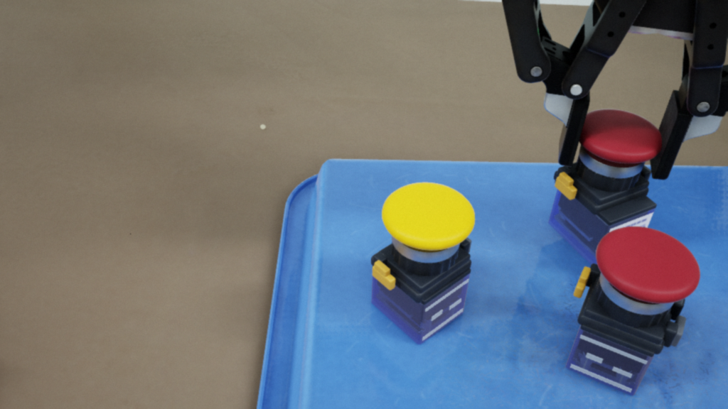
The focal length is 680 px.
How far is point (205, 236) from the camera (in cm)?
42.1
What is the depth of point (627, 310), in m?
0.276
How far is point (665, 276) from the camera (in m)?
0.265
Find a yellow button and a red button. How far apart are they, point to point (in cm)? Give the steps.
Yellow button: pixel (441, 231), depth ≈ 28.2 cm
Red button: pixel (658, 280), depth ≈ 26.4 cm
Gap across the image ≈ 8.4 cm
Depth gap = 28.2 - 26.4 = 1.8 cm
Straight-line distance = √(gap across the image² + depth gap²) = √(8.4² + 1.8²) = 8.6 cm
